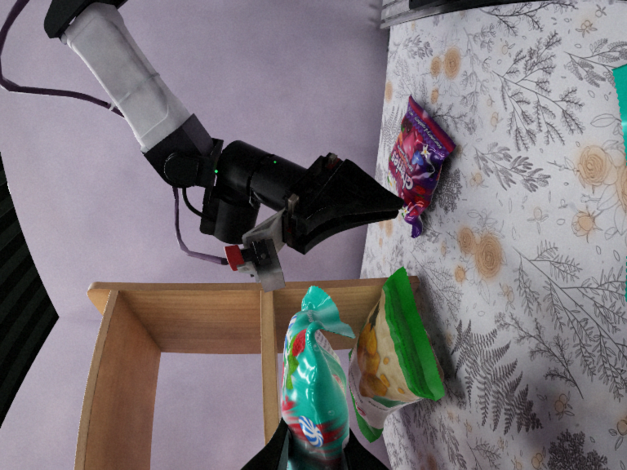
> What's the length of the vector from the teal candy bag at (317, 405) to the purple candy bag at (422, 135), in cm?
32.8 cm
> camera to the teal candy bag at (317, 405) longer than camera to the point at (311, 293)? Write 1 for yes and 0 for no.
0
> What distance is the purple candy bag at (422, 135) from the camera at, in cm?
35.4 cm
> How much distance lies between the point at (311, 293) and the point at (570, 282), point to point, in cm?
19.5 cm
